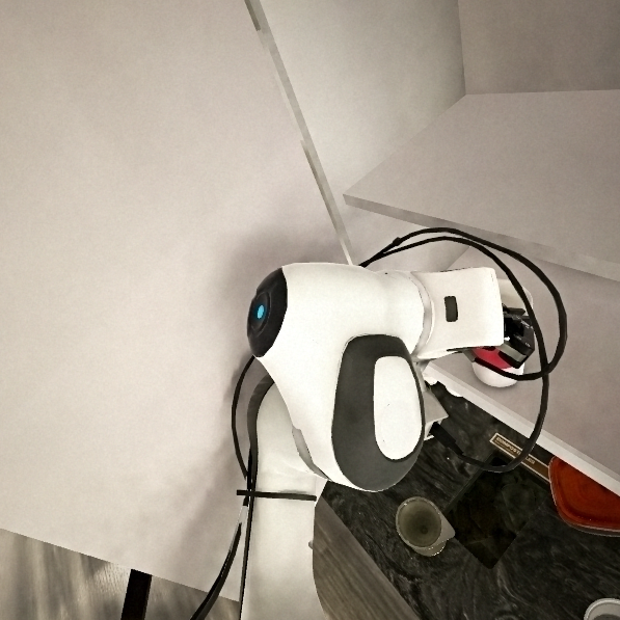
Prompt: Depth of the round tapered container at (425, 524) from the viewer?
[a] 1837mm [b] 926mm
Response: [b]

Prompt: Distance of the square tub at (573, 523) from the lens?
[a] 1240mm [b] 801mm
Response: [b]

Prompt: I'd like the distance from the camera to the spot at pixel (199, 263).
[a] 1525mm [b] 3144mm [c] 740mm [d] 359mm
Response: [d]

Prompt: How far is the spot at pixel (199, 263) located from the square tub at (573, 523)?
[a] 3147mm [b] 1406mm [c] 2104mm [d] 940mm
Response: [d]

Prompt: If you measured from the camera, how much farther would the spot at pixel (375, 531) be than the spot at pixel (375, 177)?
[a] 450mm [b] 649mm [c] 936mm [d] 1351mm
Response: [a]

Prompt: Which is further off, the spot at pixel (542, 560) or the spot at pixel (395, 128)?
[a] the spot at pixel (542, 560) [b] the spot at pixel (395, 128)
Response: [a]

